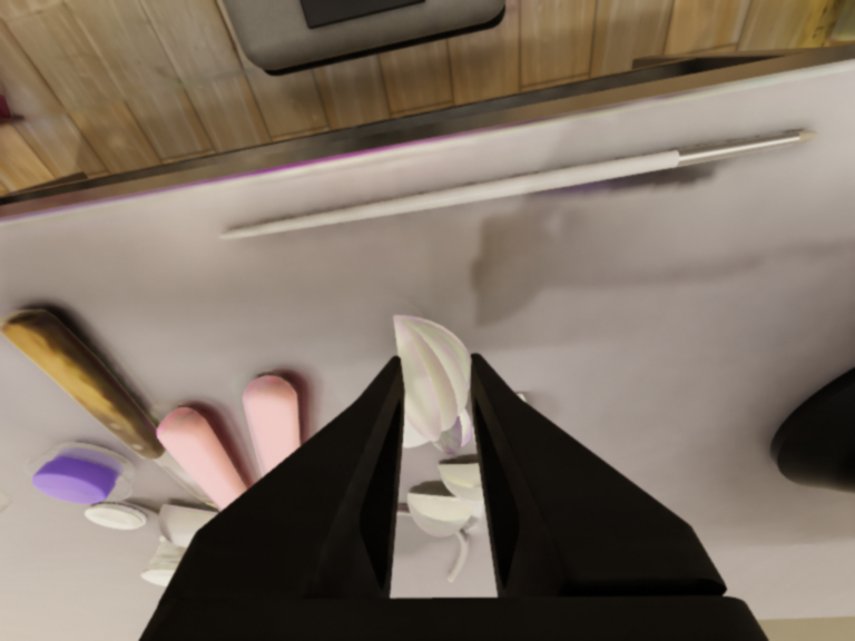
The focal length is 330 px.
How far does the wooden handled knife at column 90, row 391 sit to either side of the jaws in meters? -> left by 0.172
Find the left/right offset of the pink handled knife at column 177, row 435 relative to the tips of the gripper. Give it in meters. -> left by 0.140
Distance from the jaw tips to the wooden handled knife at column 90, row 391 along the approach axis in meters? -> 0.027
Where does the small clear dish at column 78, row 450 sit, left or right, with respect to the gripper? -> left
